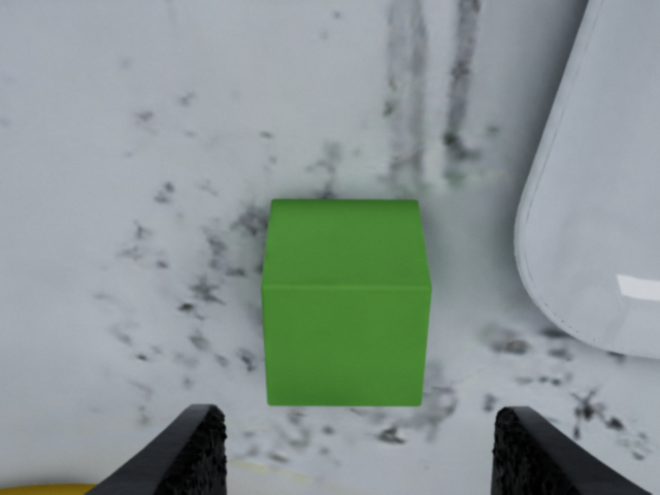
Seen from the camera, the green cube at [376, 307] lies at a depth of 0.165m.
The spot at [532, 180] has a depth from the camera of 0.162m.
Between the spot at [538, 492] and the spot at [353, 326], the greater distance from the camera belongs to the spot at [353, 326].
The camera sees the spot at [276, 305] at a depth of 0.165m.
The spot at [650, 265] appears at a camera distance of 0.190m.
